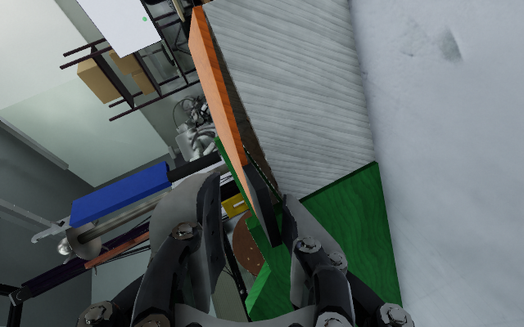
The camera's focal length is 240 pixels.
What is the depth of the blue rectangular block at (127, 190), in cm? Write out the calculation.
Real size ≈ 16.9 cm
Edge pixels: (70, 216), (166, 174)
Apparent size = √((166 - 70)² + (216 - 174)²) = 105 px
Distance = focal length · real size / apparent size = 240 · 16.9 / 105 = 38.6 cm
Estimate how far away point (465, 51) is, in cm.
8.2
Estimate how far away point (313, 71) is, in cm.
12.9
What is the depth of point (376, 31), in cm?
11.4
